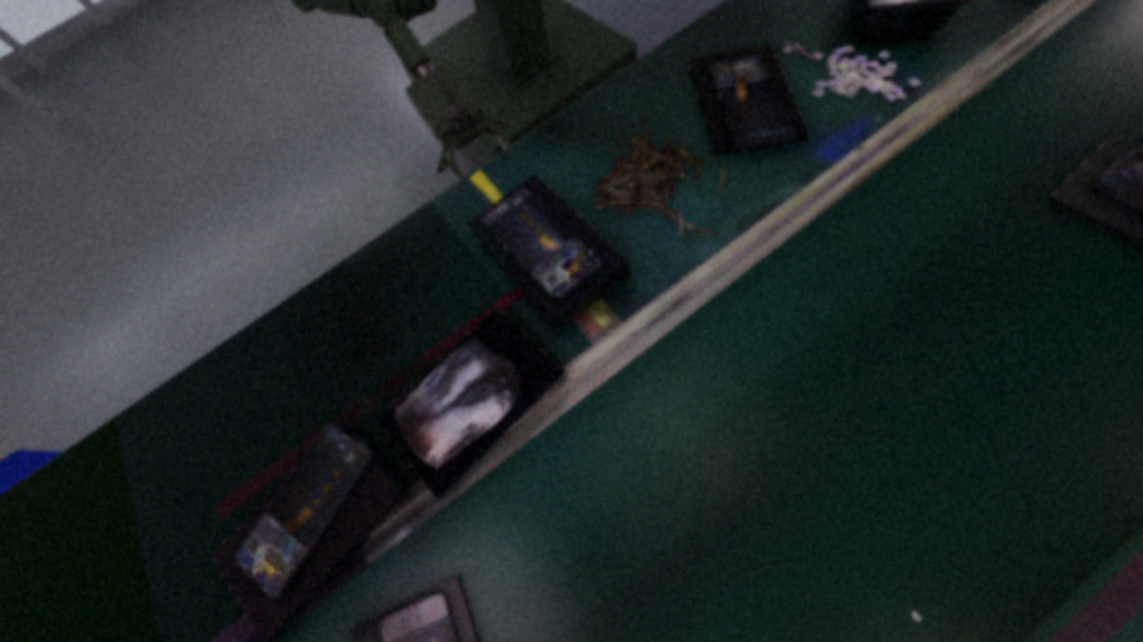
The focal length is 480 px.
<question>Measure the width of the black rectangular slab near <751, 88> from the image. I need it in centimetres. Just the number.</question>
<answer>8.0</answer>
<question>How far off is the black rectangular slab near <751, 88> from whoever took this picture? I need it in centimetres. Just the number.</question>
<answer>68.8</answer>
